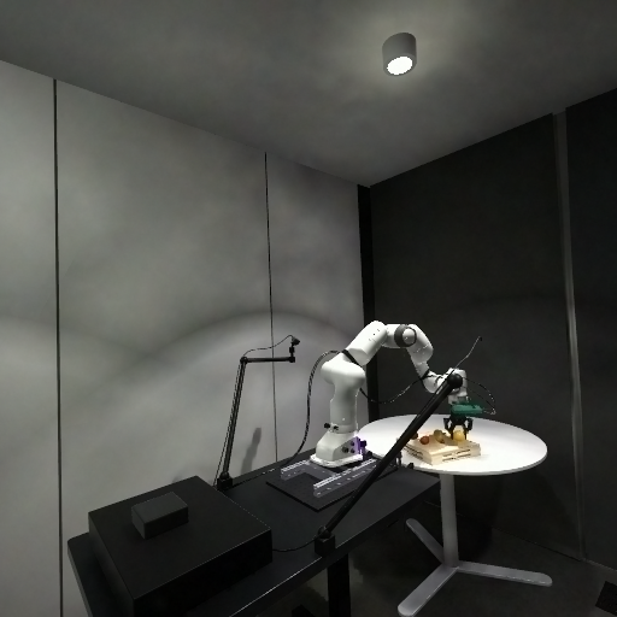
Operator: Find out if the wooden tray near (432, 457) is farther than 4 ft from the camera
Answer yes or no.
Robot: yes
Operator: Which is farther from the spot the photo was taken from, the spot at pixel (340, 412) or the spot at pixel (450, 605)?
Robot: spot at pixel (450, 605)
Operator: What distance separates the spot at pixel (505, 154) from the camera, in feet? Just the number.
Robot: 7.8
Operator: Check whether the spot at pixel (605, 163) lies at a greater depth than the spot at pixel (553, 52). Answer yes or no.
Robot: yes
Operator: What depth does the camera see the spot at pixel (611, 574) at, in feet? Just the number.
Robot: 6.5
Operator: From the camera's point of view, is the spot at pixel (169, 375) more than 3.6 ft away? Answer yes or no.
Robot: yes
